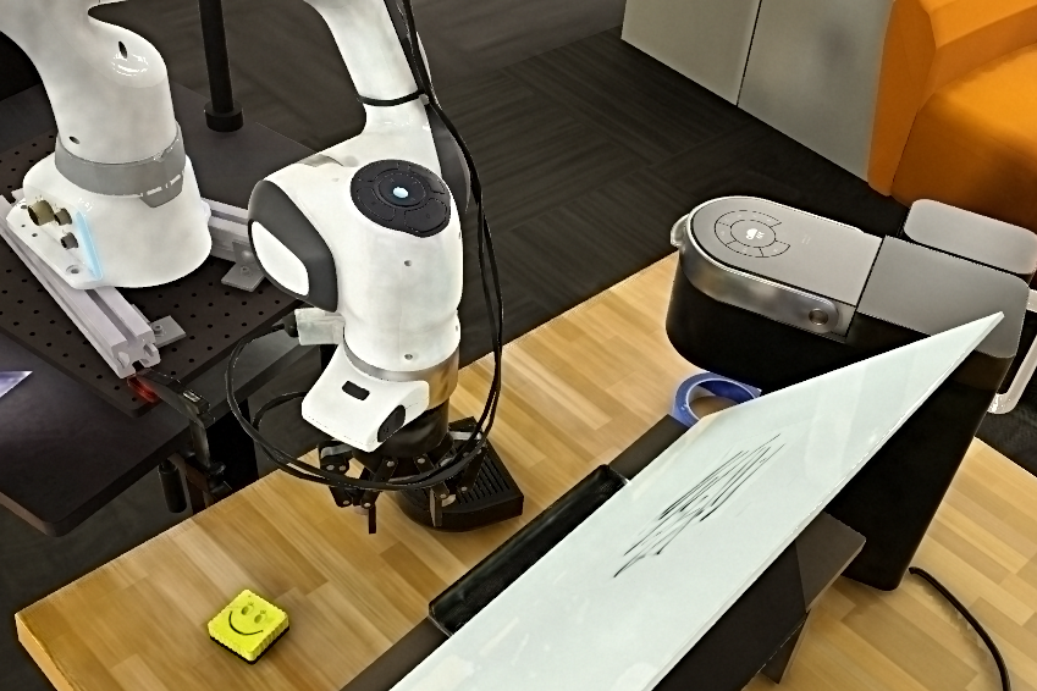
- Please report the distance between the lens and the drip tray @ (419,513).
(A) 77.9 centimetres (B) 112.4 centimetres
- B
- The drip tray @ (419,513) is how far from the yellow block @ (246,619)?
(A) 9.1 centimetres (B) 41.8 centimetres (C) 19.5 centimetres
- C
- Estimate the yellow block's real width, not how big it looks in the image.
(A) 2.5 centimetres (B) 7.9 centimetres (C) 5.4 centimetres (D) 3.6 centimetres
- C
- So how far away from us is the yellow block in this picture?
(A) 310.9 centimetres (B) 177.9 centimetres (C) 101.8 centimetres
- C
